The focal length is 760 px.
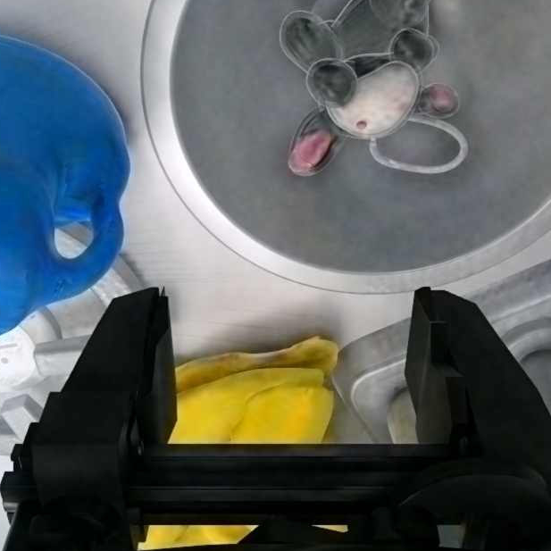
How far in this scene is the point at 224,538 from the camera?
0.316 metres

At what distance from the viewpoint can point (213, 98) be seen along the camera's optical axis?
27.9 centimetres

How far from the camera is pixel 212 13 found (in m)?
0.261

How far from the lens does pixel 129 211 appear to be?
27.4 centimetres

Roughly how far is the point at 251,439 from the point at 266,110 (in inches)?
5.00

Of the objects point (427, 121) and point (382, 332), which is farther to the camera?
point (382, 332)

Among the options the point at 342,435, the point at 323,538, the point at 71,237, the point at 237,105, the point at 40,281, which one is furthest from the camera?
the point at 342,435

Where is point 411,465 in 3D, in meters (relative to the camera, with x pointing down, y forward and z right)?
(0.033, 0.134, 0.024)

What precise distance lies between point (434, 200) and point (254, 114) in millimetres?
79

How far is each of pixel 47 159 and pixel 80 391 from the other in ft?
0.289

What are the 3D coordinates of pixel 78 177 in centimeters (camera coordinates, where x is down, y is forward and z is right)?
(-2.8, 21.7, -5.6)

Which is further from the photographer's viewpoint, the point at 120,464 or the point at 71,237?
the point at 71,237

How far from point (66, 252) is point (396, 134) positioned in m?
0.139

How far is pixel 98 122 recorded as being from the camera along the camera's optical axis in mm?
225

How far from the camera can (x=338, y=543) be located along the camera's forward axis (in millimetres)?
117

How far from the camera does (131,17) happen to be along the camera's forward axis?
0.765 feet

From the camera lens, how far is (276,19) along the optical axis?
0.939 ft
